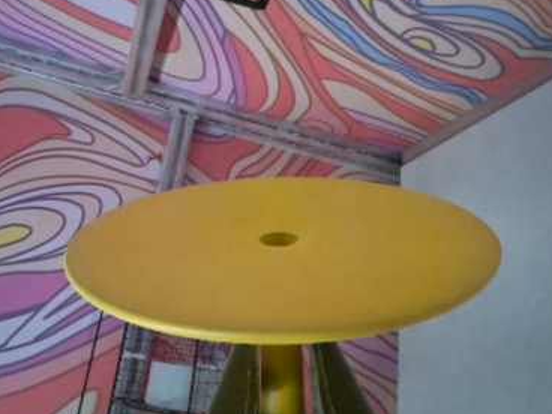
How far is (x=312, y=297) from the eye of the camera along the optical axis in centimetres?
6.3

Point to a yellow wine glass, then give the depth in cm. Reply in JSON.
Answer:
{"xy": [242, 278], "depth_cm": 7.1}

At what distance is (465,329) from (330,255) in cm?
57.5

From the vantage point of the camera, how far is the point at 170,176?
0.69 m

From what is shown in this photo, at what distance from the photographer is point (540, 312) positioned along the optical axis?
501 mm

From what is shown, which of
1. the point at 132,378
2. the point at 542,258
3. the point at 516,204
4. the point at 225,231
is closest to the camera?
the point at 225,231

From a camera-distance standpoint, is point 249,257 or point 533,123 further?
point 533,123

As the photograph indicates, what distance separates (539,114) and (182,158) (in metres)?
0.46

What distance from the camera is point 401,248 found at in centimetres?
8.1

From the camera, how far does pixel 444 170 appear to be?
696mm

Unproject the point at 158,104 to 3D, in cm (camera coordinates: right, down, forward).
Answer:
(-17.9, -15.6, 71.8)

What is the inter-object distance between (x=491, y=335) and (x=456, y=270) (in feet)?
1.80

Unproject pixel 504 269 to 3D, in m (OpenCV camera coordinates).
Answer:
(0.259, 0.070, 0.557)

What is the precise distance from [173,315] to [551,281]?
0.53m

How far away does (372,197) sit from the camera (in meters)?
0.11

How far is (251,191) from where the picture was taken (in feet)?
0.38

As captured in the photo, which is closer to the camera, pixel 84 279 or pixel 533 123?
pixel 84 279

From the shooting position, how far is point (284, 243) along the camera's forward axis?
9.5cm
